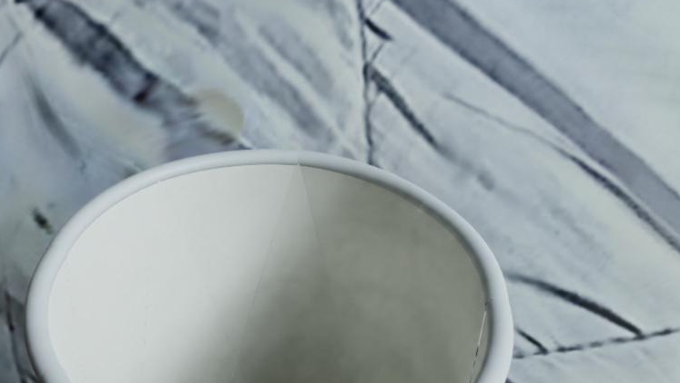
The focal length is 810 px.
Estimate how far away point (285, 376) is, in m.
0.167
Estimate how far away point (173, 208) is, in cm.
14.4
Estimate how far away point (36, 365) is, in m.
0.101
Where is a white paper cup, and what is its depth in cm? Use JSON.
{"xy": [340, 300], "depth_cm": 15.3}
